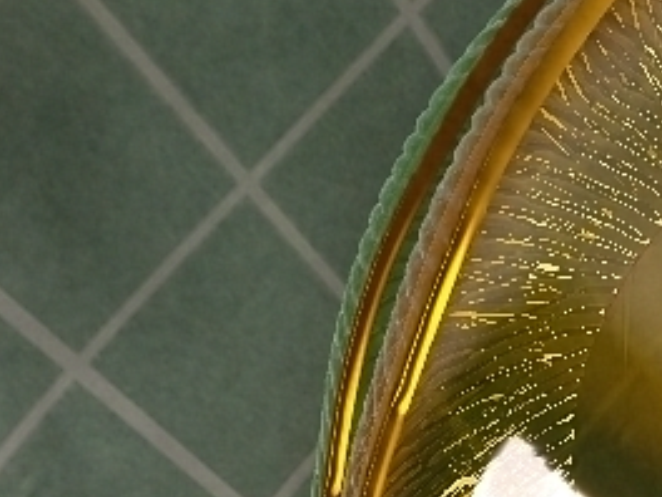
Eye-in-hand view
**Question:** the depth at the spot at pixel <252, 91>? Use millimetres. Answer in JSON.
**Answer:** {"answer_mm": 165}

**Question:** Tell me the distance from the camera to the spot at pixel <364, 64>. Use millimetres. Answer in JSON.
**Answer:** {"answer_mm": 173}

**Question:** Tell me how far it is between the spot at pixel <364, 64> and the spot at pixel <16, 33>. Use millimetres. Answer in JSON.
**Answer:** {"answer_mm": 56}

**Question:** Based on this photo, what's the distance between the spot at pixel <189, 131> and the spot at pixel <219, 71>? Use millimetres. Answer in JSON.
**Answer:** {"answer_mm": 10}

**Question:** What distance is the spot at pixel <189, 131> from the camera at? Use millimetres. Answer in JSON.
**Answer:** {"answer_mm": 161}

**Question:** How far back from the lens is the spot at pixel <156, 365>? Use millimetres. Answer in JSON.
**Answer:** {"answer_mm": 167}

